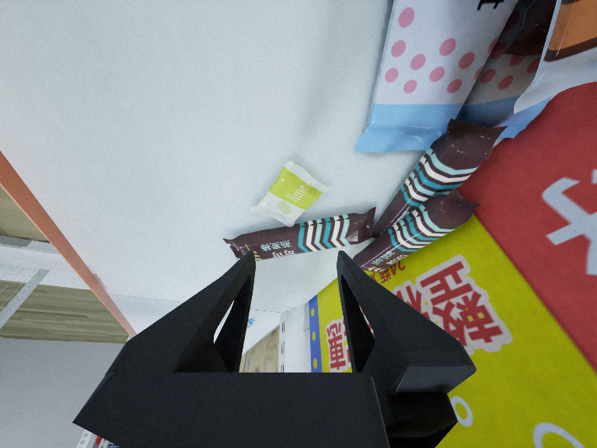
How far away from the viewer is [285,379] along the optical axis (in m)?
0.05

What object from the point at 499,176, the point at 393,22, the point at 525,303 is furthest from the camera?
the point at 499,176

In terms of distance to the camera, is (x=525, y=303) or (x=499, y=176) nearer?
(x=525, y=303)

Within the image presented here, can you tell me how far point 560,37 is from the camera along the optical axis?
6.2 centimetres

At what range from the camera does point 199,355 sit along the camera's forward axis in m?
0.06

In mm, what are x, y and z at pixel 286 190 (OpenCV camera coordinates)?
(-9, -25, 152)

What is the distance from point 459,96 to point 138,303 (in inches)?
18.39

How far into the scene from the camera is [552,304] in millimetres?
97

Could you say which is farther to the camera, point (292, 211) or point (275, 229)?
point (275, 229)

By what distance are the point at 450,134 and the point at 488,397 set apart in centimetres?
14.5

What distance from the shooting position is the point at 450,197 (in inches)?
5.16

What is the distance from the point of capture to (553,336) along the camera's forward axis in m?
0.10

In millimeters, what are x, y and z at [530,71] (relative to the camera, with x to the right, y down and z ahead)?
(112, -74, 98)

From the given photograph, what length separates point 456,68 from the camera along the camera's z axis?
0.303ft

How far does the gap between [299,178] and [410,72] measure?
3.25 inches

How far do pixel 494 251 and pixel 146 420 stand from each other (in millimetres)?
175

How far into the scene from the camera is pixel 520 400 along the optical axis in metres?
0.10
